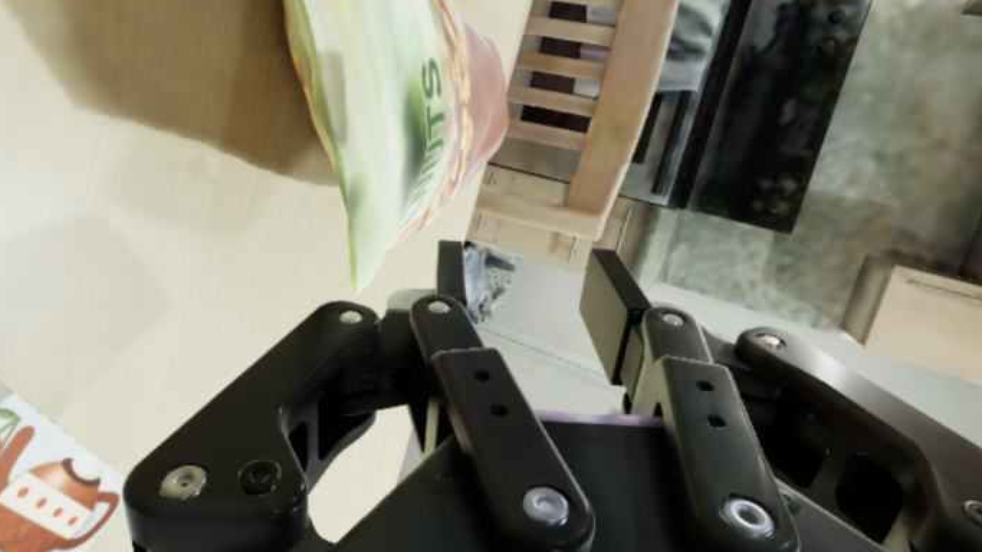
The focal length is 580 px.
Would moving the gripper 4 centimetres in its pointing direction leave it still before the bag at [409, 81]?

yep

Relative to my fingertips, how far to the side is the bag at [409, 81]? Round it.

Just about 4 centimetres to the left.

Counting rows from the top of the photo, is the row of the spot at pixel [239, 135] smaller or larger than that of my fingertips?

The row number is smaller for the spot at pixel [239, 135].

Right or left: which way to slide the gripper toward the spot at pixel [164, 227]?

Left, as far as I can tell.

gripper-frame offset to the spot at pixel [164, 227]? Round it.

It's 16 centimetres to the left, 3 centimetres down and 11 centimetres forward.

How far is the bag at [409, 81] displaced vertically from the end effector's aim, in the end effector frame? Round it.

Roughly 4 centimetres up.

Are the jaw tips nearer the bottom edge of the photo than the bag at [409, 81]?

Yep.

